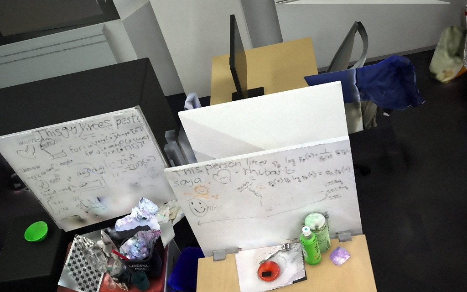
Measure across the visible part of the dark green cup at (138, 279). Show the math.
True size: about 9.7 cm
Endpoints: (135, 271), (144, 290)
Size in pixels = sqrt((144 - 135)^2 + (290 - 271)^2) = 21 px
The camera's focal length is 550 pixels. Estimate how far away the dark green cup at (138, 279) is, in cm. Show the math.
Depth = focal length * true size / size in pixels = 550 * 9.7 / 21 = 254.0 cm
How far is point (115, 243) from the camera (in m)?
2.787
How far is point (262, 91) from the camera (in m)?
3.175
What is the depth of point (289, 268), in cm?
229.6
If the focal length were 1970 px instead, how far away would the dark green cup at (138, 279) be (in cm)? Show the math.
Depth = focal length * true size / size in pixels = 1970 * 9.7 / 21 = 910.0 cm
